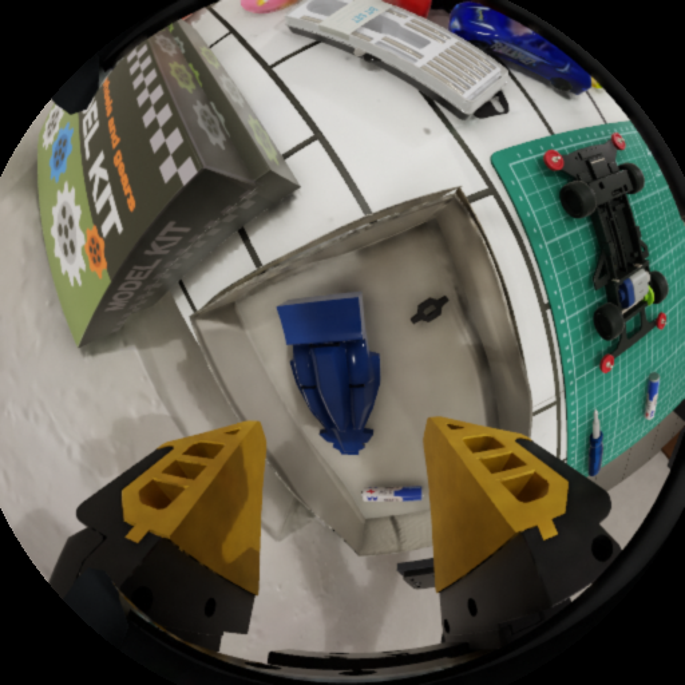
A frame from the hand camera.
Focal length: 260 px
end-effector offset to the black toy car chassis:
5.0 in right / 4.0 in up / 1.5 in forward
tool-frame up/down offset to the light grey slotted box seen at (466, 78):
6.2 in up
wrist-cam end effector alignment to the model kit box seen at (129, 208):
3.3 in left / 3.4 in up
